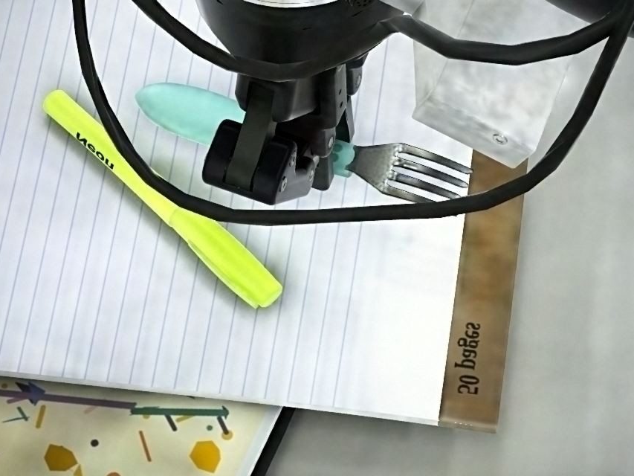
Tell me the distance between point (571, 355) and the fork at (345, 158). 12.5cm
depth from camera for the fork at (345, 158) 91.9cm
How far is point (466, 343) from me, looking through this camera? 91.8cm
Could you check if point (206, 73) is closer to the camera than 200cm? Reply YES or NO. YES
Compute the depth of point (324, 269) in camera coordinates. 93.3cm
Is point (287, 230) less than 40cm away from where the picture was taken? Reply YES or NO. NO
